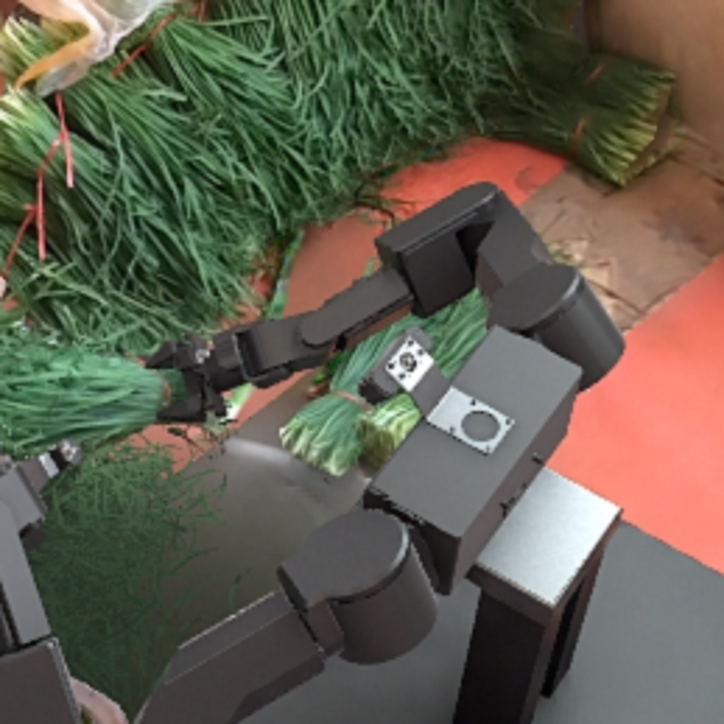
does the point at (401, 272) sit further than 5 m away from the lens
Return a boolean.
Answer:
False
How far off is the point at (23, 515) from the point at (272, 51)? In m, please.
Answer:
1.29
The point at (180, 258) and the point at (401, 272): distance? In m, please.
Answer:
0.57
Which one is closer to the lens, the point at (23, 515) or the point at (180, 258), in this image?
Answer:
point at (23, 515)
what is distance of the point at (272, 51) to the camera
In m, please.
Answer:
3.22
Which one is closer to the lens, the point at (79, 465) or the point at (521, 714), in this image?
Answer:
point at (521, 714)
What is the direct line distance between the point at (412, 510) and the point at (521, 714)? In m, please.
Answer:
0.40
Is the point at (412, 510) less than 1.3 m from the camera? Return a boolean.
Answer:
False
